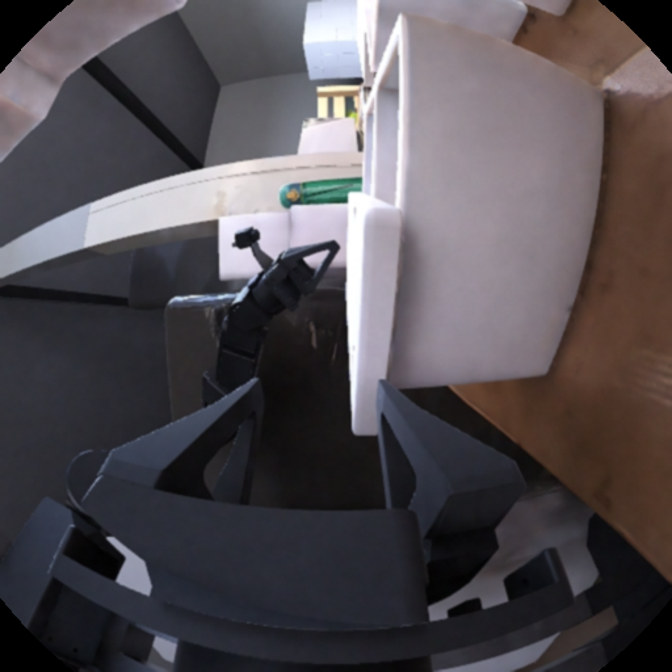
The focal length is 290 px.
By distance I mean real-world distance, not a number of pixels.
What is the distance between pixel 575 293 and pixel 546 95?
0.145m

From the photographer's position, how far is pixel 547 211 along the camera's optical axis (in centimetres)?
14.3

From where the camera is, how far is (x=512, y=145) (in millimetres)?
124

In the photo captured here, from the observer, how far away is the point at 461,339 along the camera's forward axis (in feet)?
0.626

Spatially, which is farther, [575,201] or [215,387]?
[215,387]

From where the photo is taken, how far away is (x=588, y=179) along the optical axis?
0.417 feet

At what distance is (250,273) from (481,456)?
67.7 cm

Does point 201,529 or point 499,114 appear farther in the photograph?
point 499,114

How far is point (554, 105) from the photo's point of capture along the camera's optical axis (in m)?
0.105

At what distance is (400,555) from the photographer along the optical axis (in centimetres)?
3.7

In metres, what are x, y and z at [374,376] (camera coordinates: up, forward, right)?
(-0.023, 0.163, 0.022)

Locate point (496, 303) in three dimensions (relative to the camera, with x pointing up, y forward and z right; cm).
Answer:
(2.2, 17.7, 10.8)

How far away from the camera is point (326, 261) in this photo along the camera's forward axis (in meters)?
0.410

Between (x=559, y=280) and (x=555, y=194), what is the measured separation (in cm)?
6.2

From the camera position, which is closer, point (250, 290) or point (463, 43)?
point (463, 43)

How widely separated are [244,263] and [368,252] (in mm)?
596

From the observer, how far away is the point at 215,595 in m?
0.031
